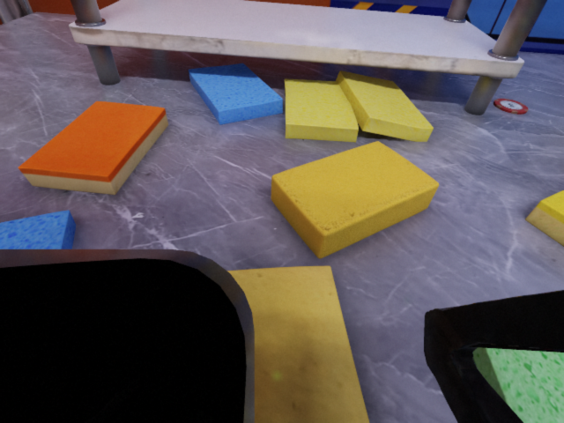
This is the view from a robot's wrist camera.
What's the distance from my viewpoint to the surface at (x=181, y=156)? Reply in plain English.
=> The depth at the surface at (x=181, y=156) is 11.2 inches.
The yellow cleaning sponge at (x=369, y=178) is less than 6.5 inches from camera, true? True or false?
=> False
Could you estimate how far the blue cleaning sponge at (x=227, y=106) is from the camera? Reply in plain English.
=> The blue cleaning sponge at (x=227, y=106) has a depth from the camera of 12.8 inches.
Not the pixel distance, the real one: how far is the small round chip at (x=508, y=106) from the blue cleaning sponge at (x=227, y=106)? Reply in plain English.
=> As the crow flies, the small round chip at (x=508, y=106) to the blue cleaning sponge at (x=227, y=106) is 14.0 inches.
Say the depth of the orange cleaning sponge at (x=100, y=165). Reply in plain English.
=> Measured from the camera, the orange cleaning sponge at (x=100, y=165) is 9.3 inches away.
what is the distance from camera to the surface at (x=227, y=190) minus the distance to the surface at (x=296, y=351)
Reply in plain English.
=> The extra depth of the surface at (x=227, y=190) over the surface at (x=296, y=351) is 4.3 inches.
